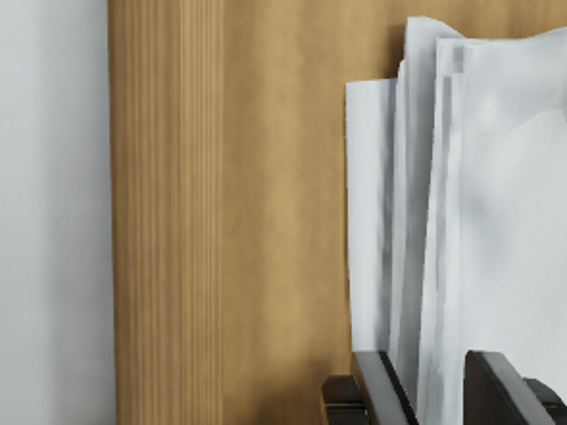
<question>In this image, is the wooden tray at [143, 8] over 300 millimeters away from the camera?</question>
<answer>no</answer>
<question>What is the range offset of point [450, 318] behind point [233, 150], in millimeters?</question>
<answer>I'd say 25 millimeters.</answer>
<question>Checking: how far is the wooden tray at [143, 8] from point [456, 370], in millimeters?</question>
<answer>About 103 millimeters, straight-line.</answer>
